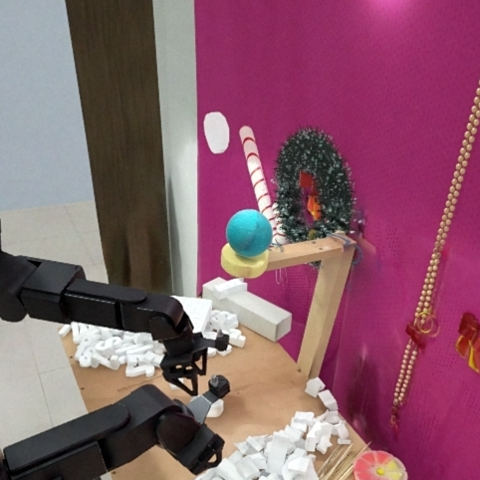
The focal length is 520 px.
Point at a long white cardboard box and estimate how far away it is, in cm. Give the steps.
Position in the image: (266, 313)
Edge pixels: (202, 287), (289, 331)
Apparent span = sqrt((289 - 202)^2 + (331 - 287)^2) = 97 px
Actual span: about 28.0 cm
Distance from the camera = focal length * actual span / apparent span = 520 * 28.0 / 97 = 150.1 cm
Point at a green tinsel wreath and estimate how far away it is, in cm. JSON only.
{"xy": [295, 172], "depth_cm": 122.4}
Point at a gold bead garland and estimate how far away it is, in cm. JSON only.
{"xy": [413, 332], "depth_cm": 107.4}
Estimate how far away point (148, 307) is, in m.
0.987
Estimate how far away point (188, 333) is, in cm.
102.6
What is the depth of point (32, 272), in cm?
103.6
